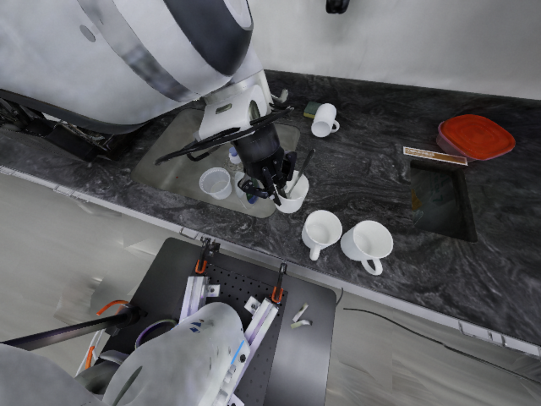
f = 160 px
1. Estimate the true distance between the white mug at (x=320, y=126) and the clear plastic tub at (x=215, y=176). Use metres. Roughly is fine. Return JSON.
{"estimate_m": 0.44}
2. Give the depth of the spot at pixel (x=155, y=331) relative to the camera. Use metres. Roughly is fine. Return JSON.
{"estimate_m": 0.45}
3. Is the spot at pixel (x=265, y=79) at less than 0.09 meters from the camera? Return JSON.
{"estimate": false}
4. Answer this for the image: the white mug at (x=320, y=126) closer to the camera than the clear plastic tub at (x=215, y=176)? Return JSON.
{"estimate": true}
